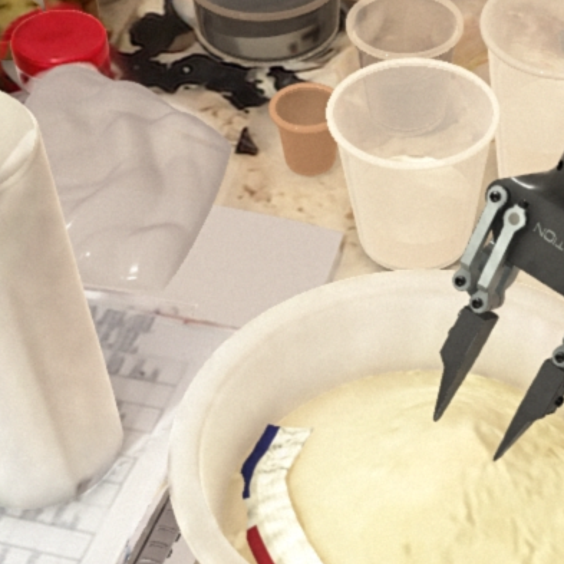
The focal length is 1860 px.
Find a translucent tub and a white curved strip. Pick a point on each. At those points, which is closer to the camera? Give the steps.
Translucent tub: pixel (403, 152), depth ≈ 125.4 cm
White curved strip: pixel (276, 518), depth ≈ 98.6 cm
Comparison: 98.6 < 125.4
Answer: white curved strip
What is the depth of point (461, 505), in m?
0.958
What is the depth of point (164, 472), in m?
1.095
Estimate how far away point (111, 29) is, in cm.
140.2
